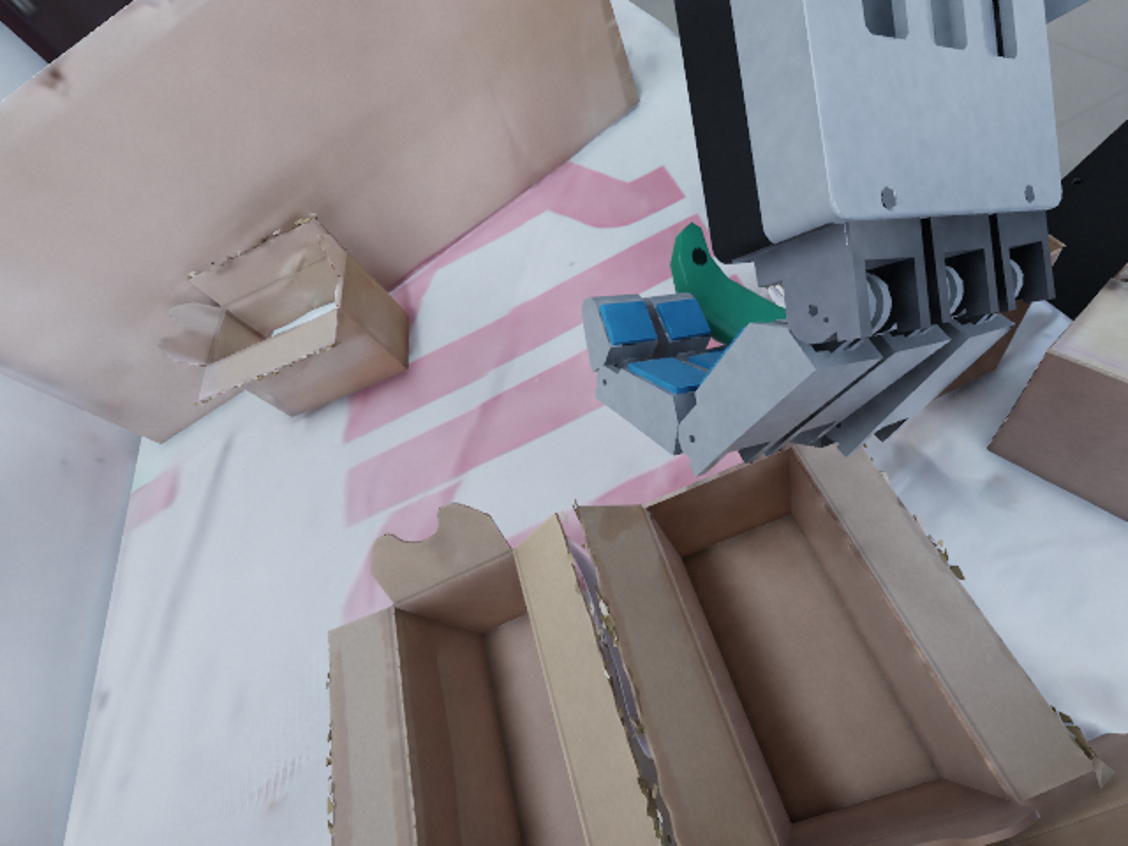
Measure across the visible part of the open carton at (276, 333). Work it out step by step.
Real size ≈ 24.4 cm
Edges: (206, 369), (377, 282)
Size in pixels = √((377 − 206)² + (369 − 282)²) = 192 px
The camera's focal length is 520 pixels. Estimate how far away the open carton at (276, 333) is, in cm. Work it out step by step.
Depth = focal length × real size / size in pixels = 520 × 24.4 / 192 = 66.1 cm
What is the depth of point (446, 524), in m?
0.384
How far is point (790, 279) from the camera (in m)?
0.131
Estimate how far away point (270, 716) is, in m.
0.563
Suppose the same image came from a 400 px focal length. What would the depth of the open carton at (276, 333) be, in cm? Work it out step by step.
Depth = focal length × real size / size in pixels = 400 × 24.4 / 192 = 50.8 cm
